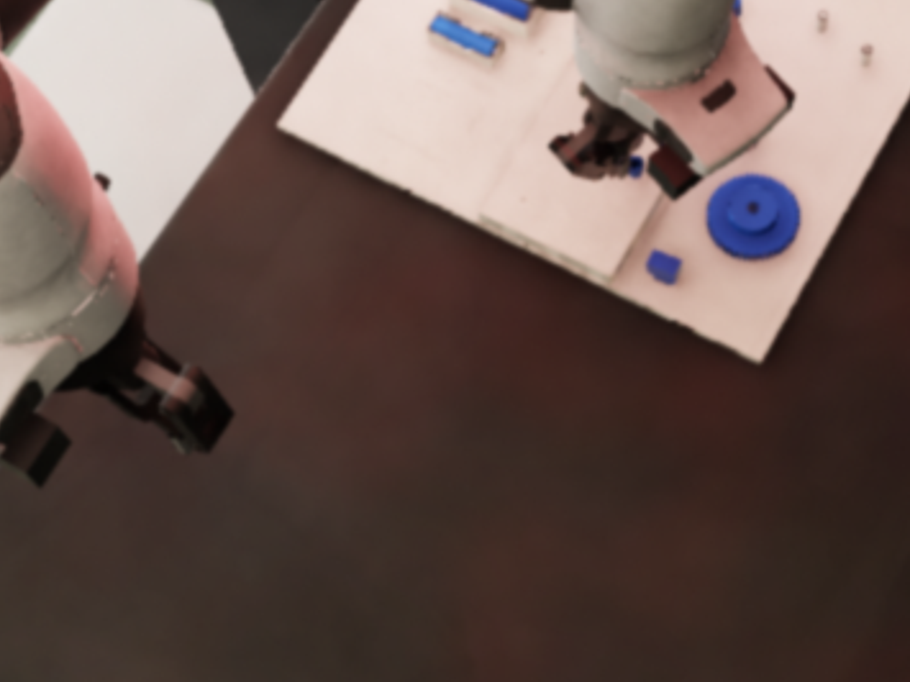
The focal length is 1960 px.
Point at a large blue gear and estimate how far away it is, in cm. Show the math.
Pixel: (752, 208)
Endpoints: (708, 216), (799, 216)
Span in pixels = 799 - 708 = 91 px
True span ~ 6.0 cm
Depth = focal length * true span / span in pixels = 1960 * 6.0 / 91 = 129.2 cm
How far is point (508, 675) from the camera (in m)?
1.24
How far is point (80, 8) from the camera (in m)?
2.11
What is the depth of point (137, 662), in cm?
127.6
